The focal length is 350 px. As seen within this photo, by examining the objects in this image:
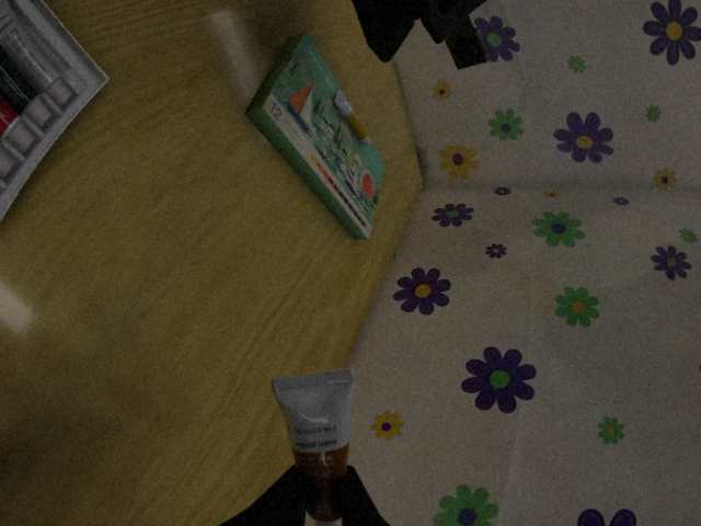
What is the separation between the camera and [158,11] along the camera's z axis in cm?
14.2

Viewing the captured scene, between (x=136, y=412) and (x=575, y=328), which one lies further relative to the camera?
(x=575, y=328)

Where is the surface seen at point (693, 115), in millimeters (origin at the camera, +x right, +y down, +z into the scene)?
(496, -213, 299)

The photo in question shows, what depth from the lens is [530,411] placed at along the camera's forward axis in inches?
10.33

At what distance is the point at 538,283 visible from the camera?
357 millimetres

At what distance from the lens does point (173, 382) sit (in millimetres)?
172

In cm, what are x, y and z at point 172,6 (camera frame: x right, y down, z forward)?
(-10.5, -15.2, 14.9)

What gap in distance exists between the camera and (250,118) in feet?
0.71

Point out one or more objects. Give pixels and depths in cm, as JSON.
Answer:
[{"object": "reddish brown paint tube", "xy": [315, 446], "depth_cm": 7.5}, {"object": "teal paint set box", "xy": [329, 171], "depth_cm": 28.2}, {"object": "yellow ochre paint tube", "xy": [354, 122], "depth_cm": 30.0}]

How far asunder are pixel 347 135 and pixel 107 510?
1.099ft

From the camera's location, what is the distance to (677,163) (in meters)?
0.36

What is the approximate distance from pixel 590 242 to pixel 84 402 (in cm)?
50.0

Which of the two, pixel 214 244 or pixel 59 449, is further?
pixel 214 244

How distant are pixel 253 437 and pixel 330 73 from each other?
0.30m

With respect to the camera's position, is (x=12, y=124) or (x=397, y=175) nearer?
(x=12, y=124)

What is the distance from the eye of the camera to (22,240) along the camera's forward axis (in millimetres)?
99

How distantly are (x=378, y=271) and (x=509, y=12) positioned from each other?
38.9 centimetres

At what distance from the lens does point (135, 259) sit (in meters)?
0.15
